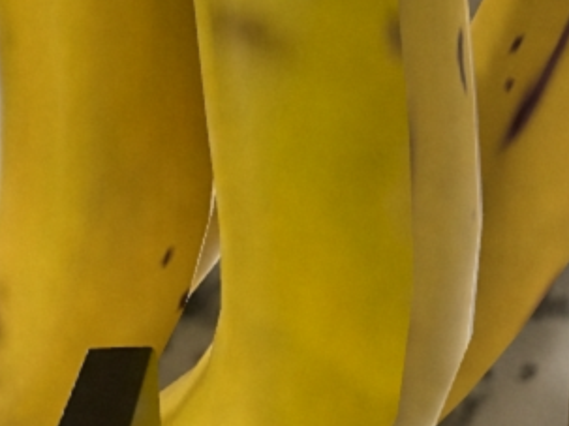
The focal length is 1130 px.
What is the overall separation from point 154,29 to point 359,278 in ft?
0.171

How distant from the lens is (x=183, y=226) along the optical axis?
0.179 m

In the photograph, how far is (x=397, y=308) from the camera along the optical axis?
140 mm

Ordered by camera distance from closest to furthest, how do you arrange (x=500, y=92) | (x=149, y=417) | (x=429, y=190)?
(x=149, y=417), (x=429, y=190), (x=500, y=92)

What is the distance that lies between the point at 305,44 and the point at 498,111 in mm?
53

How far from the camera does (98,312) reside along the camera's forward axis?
18.1 cm

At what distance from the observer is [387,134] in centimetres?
13.1

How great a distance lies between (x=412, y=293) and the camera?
0.139 metres

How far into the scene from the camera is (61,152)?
0.168 m

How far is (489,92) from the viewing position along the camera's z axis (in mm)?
174

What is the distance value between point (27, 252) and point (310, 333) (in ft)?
0.189

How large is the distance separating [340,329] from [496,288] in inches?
1.78

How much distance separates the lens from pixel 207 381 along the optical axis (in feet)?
0.542

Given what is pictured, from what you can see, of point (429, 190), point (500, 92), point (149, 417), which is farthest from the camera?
point (500, 92)

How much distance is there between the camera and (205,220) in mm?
181

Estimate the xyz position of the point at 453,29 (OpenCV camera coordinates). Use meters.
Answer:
(0.021, -0.023, 0.138)

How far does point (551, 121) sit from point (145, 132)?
0.061m

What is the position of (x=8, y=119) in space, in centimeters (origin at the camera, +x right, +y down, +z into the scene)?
(-4.2, -1.4, 17.6)

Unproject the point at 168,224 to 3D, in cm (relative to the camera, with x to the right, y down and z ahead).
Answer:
(-1.8, 0.2, 17.7)

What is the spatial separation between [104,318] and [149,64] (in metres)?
0.043

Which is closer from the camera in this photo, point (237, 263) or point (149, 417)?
point (149, 417)

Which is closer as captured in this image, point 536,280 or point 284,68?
point 284,68
